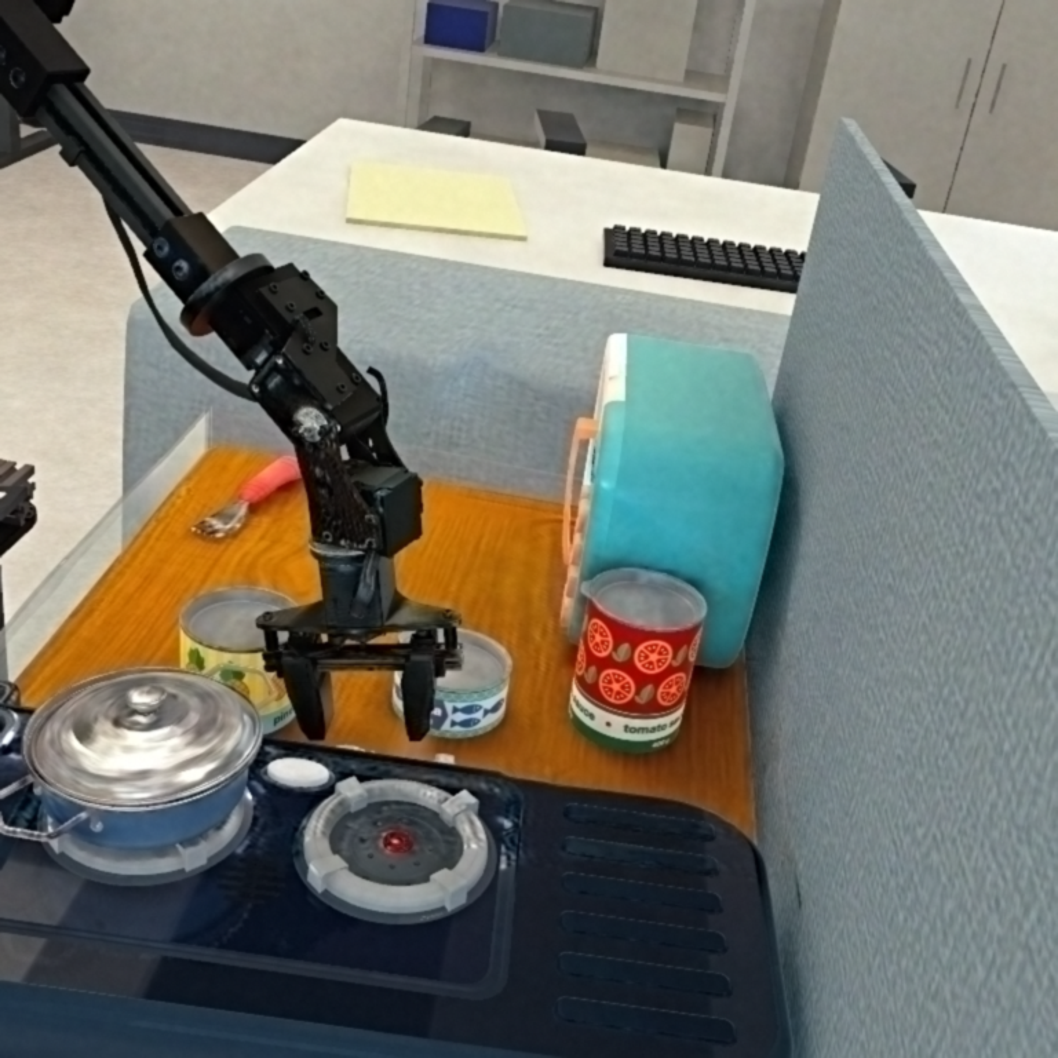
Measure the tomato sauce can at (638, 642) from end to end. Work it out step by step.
Actual span: about 10.5 cm
Edge pixels: (627, 752), (646, 569)
Span in the image = sqrt((646 - 627)^2 + (752 - 569)^2) = 184 px
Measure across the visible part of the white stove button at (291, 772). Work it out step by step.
Actual span: about 2.8 cm
Edge pixels: (267, 772), (327, 772)
Span in the image = 327 - 267 = 60 px
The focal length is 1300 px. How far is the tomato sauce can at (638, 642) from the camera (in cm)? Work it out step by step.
Depth = focal length * actual span / span in the image = 1300 * 10.5 / 184 = 74.2 cm
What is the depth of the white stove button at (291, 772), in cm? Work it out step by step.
Depth = focal length * actual span / span in the image = 1300 * 2.8 / 60 = 60.7 cm
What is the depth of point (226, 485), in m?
0.952
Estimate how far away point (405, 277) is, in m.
1.101
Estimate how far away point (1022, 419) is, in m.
0.403
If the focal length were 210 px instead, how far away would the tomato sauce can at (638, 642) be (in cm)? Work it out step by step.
Depth = focal length * actual span / span in the image = 210 * 10.5 / 184 = 12.0 cm
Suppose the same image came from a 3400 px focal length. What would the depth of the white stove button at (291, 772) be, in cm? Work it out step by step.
Depth = focal length * actual span / span in the image = 3400 * 2.8 / 60 = 158.7 cm
